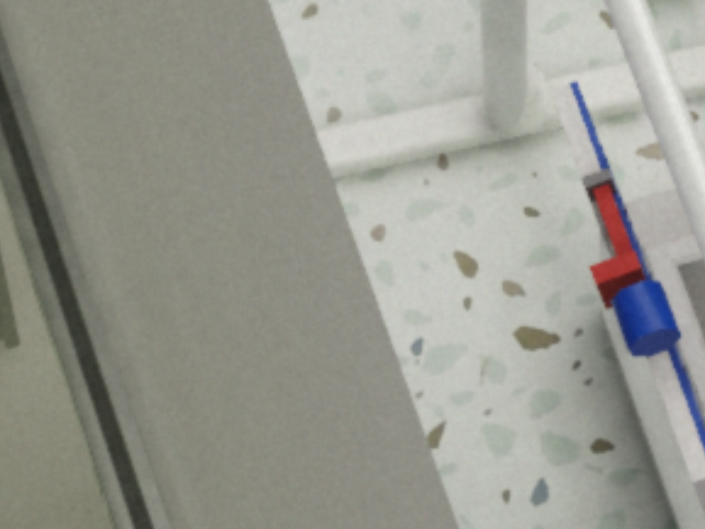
Give me the range from the camera to the surface at (130, 13). Answer in a sentence.

The z-distance from the camera to the surface at (130, 13) is 6.9 ft.

I need to know: is the surface at (420, 469) over 2.8 ft from the camera?

yes

hey which is further back, the surface at (142, 500) or the surface at (642, 347)
Answer in a sentence.

Of the two, the surface at (142, 500) and the surface at (642, 347), the farther is the surface at (142, 500).

depth of the surface at (376, 481)
Answer in a sentence.

The distance between the lens and the surface at (376, 481) is 5.5 ft.

How far back from the lens is the surface at (598, 313)? Answer in a sentence.

Judging by eye, the surface at (598, 313) is 9.6 ft from the camera.

depth of the surface at (325, 305)
Answer in a sentence.

The picture puts the surface at (325, 305) at a depth of 5.5 ft.

